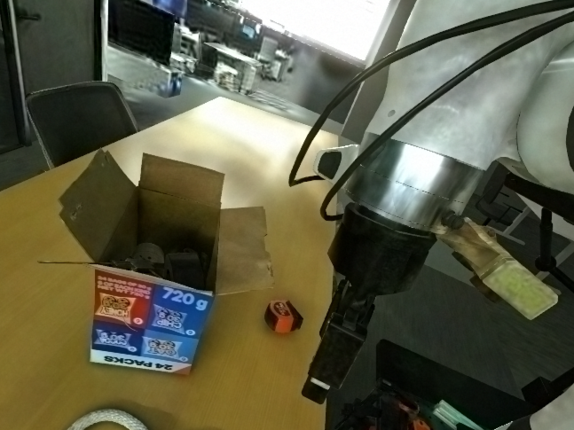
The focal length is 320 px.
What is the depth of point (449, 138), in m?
0.192
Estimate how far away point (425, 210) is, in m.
0.208
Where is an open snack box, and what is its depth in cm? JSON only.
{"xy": [169, 326], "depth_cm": 51.6}
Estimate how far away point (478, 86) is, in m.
0.180
